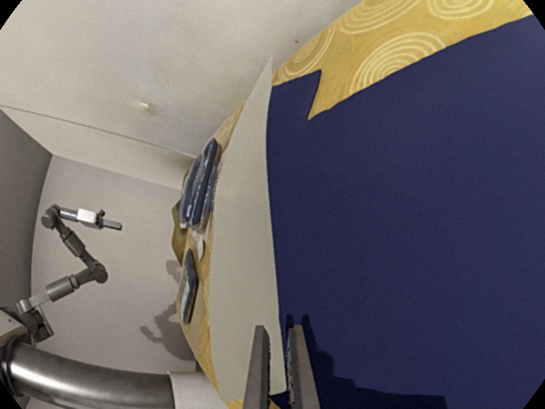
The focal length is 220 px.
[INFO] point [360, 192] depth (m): 0.181
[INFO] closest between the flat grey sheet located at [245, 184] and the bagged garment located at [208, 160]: flat grey sheet
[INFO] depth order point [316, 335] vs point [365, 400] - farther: point [316, 335]
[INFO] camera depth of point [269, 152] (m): 0.356
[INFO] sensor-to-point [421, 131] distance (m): 0.137
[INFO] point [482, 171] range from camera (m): 0.093
